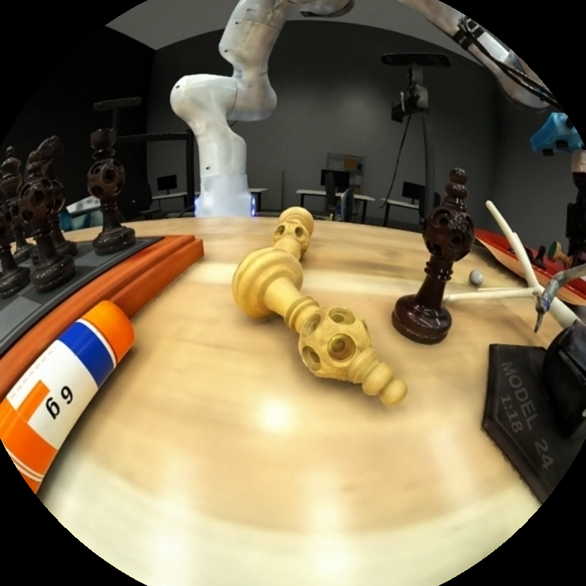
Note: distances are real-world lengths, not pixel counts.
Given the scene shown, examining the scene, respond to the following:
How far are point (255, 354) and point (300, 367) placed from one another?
0.016 m

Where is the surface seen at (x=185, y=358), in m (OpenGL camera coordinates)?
(-0.038, -0.023, -0.070)

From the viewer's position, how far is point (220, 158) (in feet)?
1.288

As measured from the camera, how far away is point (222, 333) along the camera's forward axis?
0.083 m

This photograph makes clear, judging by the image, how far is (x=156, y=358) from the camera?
0.223 ft

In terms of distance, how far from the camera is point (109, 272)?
0.272 ft

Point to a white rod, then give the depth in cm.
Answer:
[499,294], 8.7 cm

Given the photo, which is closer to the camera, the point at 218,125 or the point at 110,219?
the point at 110,219

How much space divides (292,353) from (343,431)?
0.033m

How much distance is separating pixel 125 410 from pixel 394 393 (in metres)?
0.075

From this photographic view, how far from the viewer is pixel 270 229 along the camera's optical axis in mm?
232

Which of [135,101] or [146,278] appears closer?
[146,278]

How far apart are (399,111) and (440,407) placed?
670 mm

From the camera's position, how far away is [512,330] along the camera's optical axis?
85mm

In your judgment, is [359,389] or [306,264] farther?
[306,264]

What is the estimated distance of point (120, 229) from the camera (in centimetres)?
10.6

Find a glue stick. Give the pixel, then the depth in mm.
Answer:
(62, 396), 31 mm

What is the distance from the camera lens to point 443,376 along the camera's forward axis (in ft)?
0.212

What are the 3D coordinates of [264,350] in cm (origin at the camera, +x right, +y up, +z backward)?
(-1.0, -2.0, -7.7)
